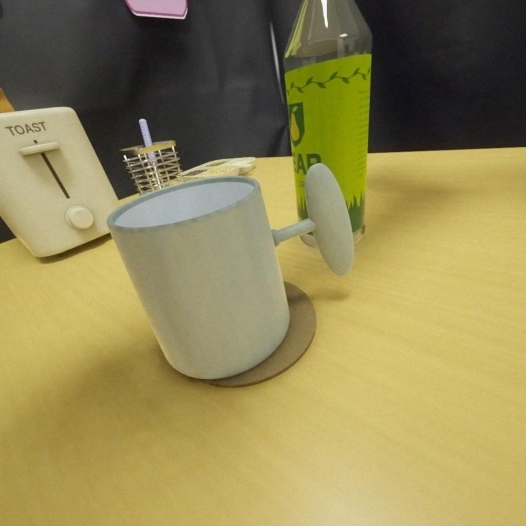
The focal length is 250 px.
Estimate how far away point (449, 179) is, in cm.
36.0
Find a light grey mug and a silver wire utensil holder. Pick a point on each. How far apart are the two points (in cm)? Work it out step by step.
Light grey mug: at (200, 309), depth ≈ 12.0 cm
Silver wire utensil holder: at (169, 143), depth ≈ 46.8 cm
Offset in the image plane ≈ 28.0 cm
Depth offset = 46.8 - 12.0 = 34.8 cm
Total distance = √(offset in the image plane² + depth offset²) = √(28.0² + 34.8²) = 44.7 cm
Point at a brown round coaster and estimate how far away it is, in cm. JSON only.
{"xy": [265, 370], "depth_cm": 14.5}
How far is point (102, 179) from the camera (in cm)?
36.0
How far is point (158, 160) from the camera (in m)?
0.761
